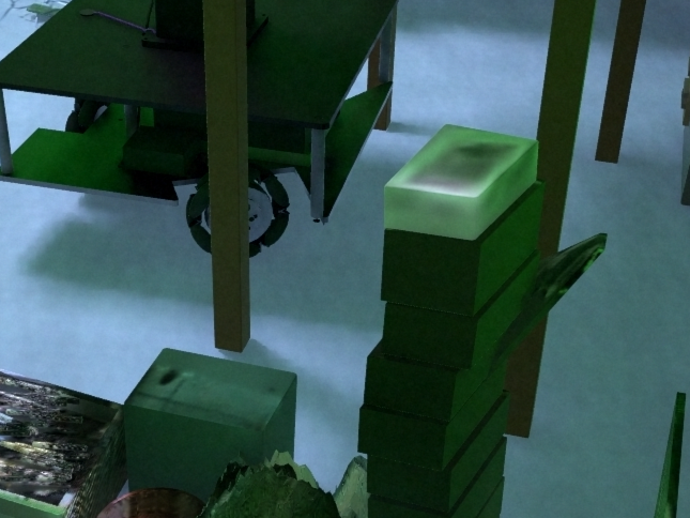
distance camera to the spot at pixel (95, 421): 1.6 meters
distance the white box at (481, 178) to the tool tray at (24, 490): 0.7 meters
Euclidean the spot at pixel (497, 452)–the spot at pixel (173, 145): 0.9 meters
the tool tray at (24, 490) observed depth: 1.5 meters
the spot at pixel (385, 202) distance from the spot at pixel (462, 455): 0.3 meters
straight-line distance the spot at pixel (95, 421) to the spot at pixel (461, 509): 0.5 meters
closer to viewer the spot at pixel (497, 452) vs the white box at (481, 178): the white box at (481, 178)
